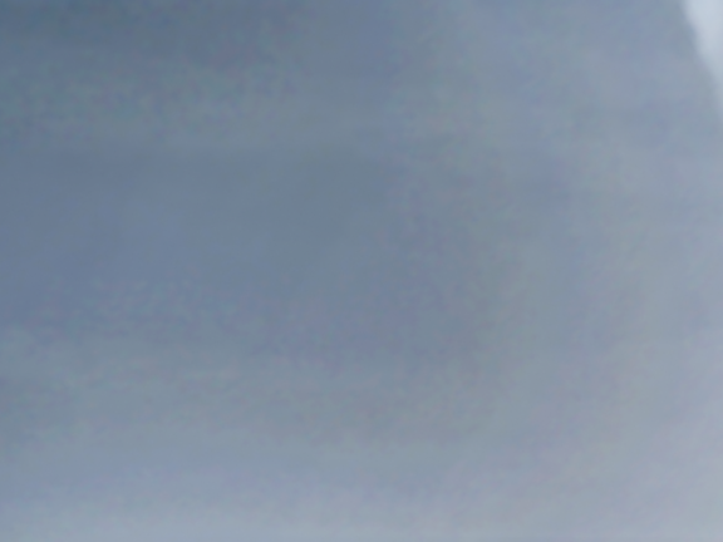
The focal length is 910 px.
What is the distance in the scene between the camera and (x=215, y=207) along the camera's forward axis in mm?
102

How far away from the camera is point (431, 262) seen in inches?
4.22

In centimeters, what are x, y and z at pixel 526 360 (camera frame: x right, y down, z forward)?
(2.0, 1.1, 11.2)

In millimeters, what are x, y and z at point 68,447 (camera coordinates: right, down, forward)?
(-35, 21, 107)

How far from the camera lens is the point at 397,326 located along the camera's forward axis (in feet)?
0.357

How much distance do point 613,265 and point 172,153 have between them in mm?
54

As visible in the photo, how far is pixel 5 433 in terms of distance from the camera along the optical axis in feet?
0.344

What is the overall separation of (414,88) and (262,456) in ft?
0.156

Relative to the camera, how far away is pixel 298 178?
0.102 meters

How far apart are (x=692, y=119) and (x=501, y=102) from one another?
0.023 m

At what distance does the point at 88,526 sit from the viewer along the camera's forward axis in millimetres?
110

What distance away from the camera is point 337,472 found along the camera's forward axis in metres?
0.113

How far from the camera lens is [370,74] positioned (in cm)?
10.0

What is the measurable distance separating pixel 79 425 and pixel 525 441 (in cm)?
5.5

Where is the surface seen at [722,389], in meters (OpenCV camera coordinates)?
(0.046, 0.015, 0.117)

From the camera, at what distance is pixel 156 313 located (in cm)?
10.4

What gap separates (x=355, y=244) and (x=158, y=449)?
34mm

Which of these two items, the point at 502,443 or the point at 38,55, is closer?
the point at 38,55
